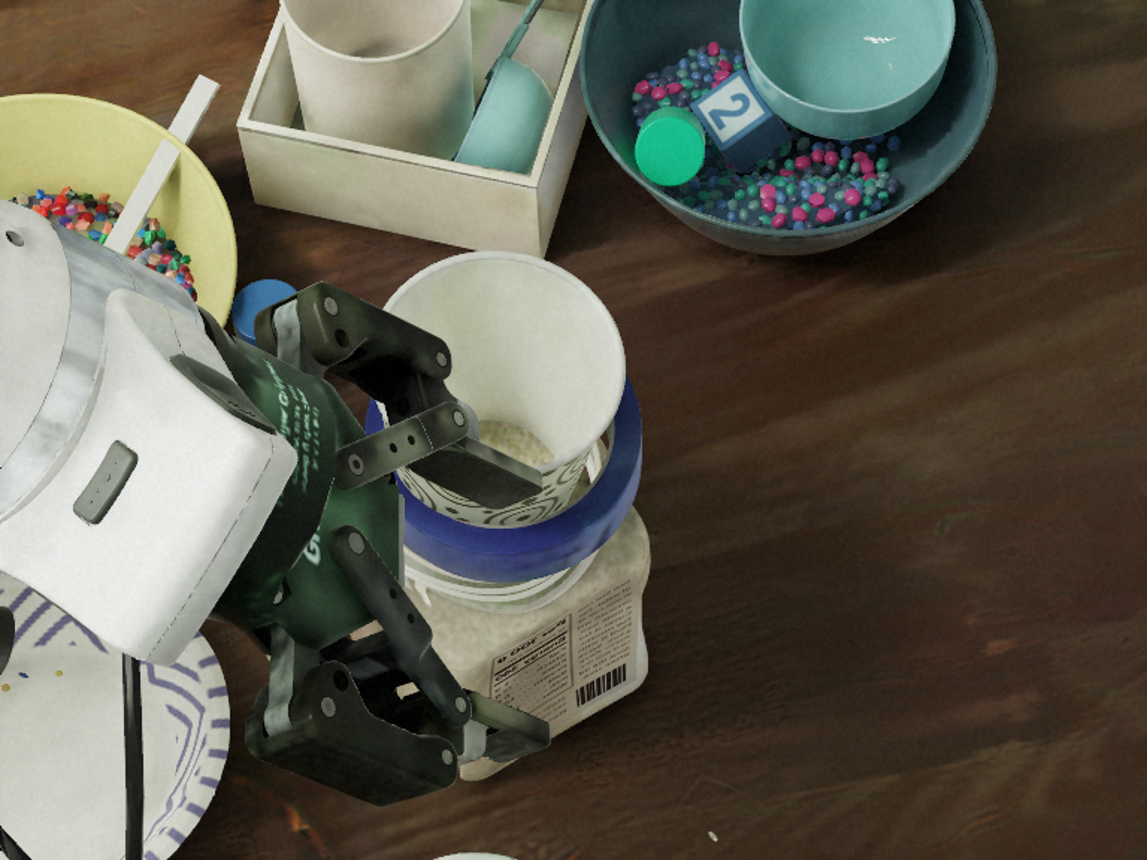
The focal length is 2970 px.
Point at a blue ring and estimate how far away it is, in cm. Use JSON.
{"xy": [493, 553], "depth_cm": 102.6}
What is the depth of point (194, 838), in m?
1.165
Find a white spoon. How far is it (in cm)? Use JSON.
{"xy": [138, 200], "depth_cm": 123.8}
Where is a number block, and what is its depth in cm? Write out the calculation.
Position in the image: (740, 126)
Endpoints: (715, 86), (765, 156)
Size in the image = √((765 − 715)² + (156 − 86)²) = 86 px
Real size ≈ 3.8 cm
Depth = focal length × real size / size in the image = 2970 × 3.8 / 86 = 131.2 cm
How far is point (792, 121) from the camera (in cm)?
126.2
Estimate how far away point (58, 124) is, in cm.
125.7
